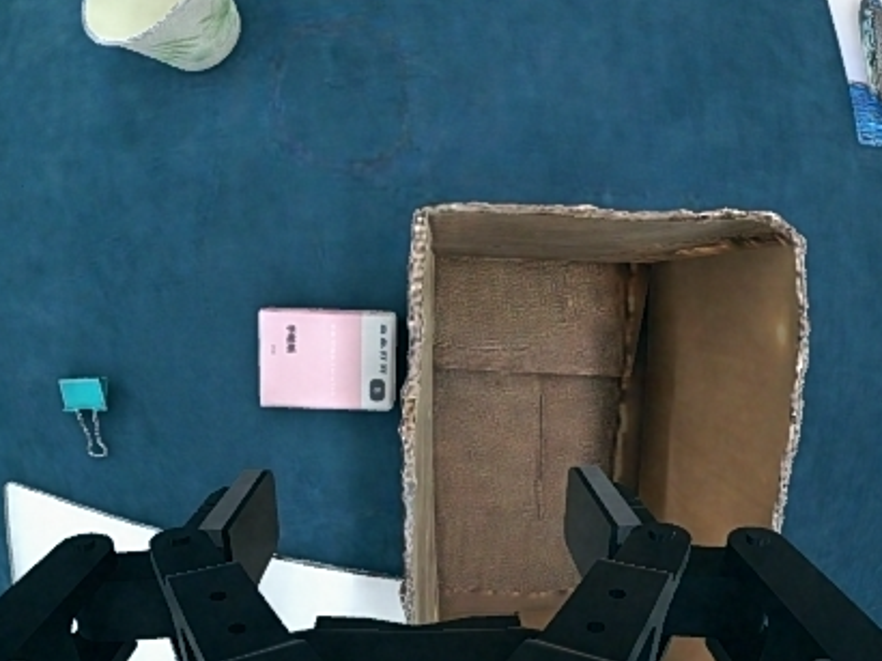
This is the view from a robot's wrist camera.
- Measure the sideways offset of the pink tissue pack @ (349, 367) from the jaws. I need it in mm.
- It comes to 39 mm left.
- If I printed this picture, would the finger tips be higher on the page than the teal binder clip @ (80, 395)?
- No.
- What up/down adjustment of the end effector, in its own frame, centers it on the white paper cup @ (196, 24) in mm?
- Move 184 mm up.
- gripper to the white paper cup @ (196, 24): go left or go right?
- left
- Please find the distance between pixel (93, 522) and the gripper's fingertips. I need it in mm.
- Estimated at 306 mm.
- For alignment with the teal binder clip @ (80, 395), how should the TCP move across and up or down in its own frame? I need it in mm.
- The sideways and vertical offset from the gripper's axis to the teal binder clip @ (80, 395) is 212 mm left and 24 mm down.
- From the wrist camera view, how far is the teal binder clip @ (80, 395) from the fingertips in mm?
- About 278 mm.
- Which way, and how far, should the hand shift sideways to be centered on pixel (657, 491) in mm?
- Roughly 131 mm right for pixel (657, 491).
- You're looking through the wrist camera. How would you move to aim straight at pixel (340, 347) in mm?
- 43 mm left and 10 mm up, then it's aligned.
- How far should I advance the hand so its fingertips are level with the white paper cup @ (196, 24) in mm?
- Looks like 148 mm.
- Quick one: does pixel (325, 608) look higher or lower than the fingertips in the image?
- Pixel (325, 608) is lower in the image.
